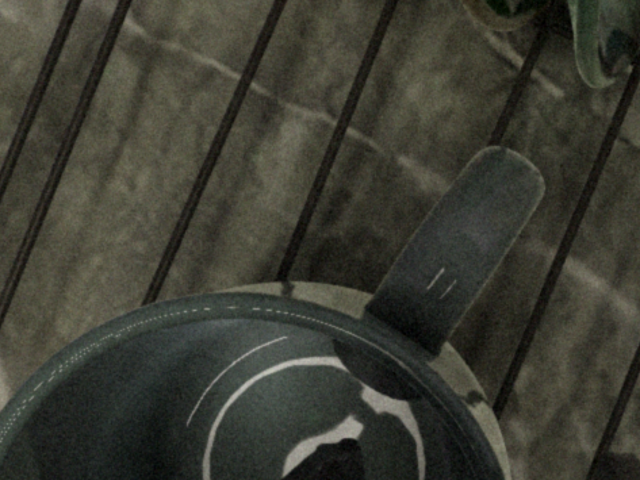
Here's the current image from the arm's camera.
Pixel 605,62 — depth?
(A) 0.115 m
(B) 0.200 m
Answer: B
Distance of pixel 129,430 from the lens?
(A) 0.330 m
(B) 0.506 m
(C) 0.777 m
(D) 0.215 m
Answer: D
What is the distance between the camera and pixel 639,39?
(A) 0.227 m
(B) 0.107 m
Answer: A
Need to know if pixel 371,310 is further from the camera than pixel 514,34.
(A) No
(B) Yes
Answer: A
